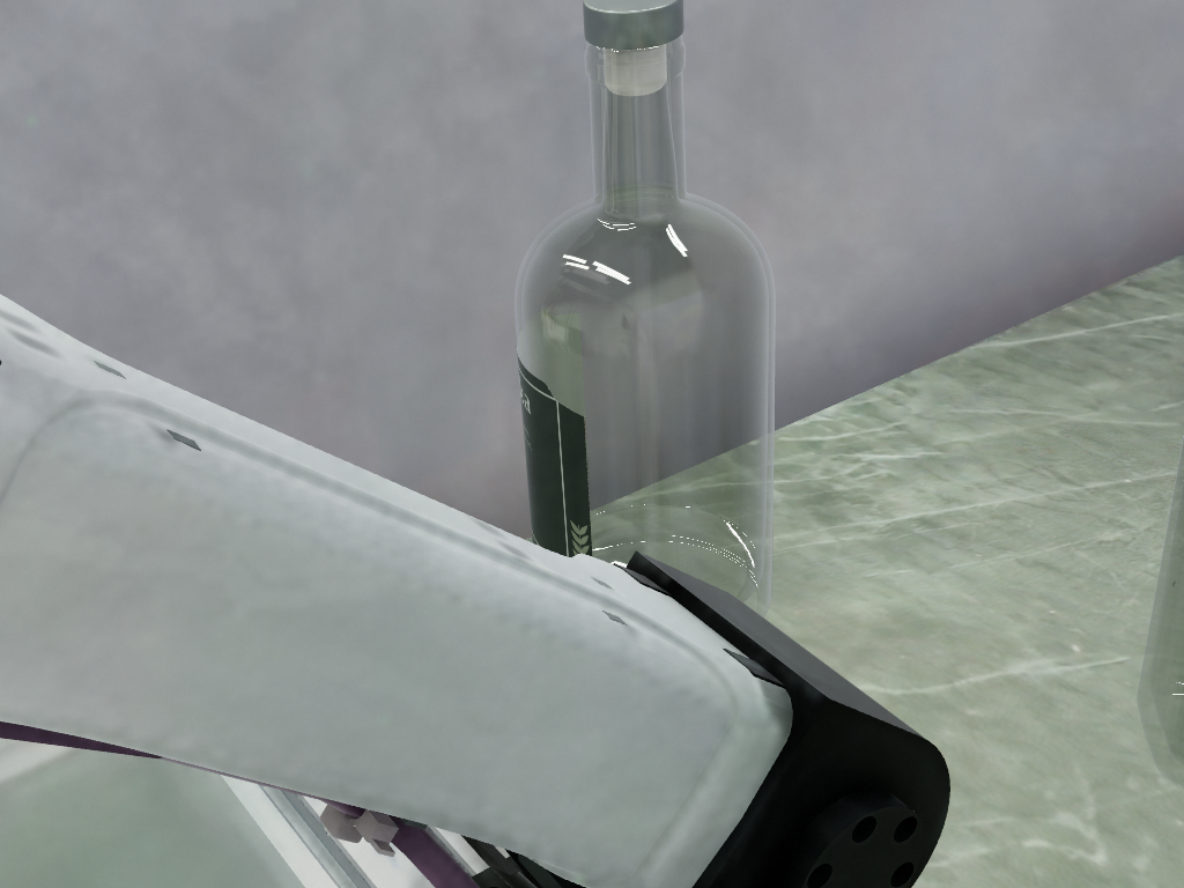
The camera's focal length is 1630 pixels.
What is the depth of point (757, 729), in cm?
32.1
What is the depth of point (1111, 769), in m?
0.536
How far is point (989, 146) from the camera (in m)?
0.784
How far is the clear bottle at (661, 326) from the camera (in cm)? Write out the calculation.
Physical span ≈ 8.8 cm
Edges: (515, 326), (775, 326)
Apparent span = 775 - 515 = 260 px
Depth = focal length × physical span / apparent span = 1630 × 8.8 / 260 = 55.2 cm
